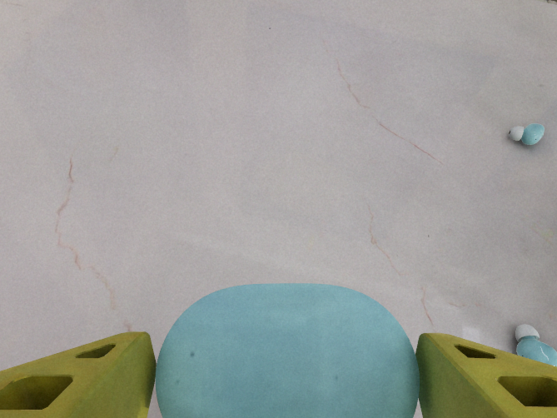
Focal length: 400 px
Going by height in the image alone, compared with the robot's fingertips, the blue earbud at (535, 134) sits higher.
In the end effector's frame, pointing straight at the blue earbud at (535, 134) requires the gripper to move down.
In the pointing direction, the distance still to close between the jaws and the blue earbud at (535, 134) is 26.4 centimeters.
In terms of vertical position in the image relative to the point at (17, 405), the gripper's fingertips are further up.
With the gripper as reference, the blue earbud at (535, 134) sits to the right.
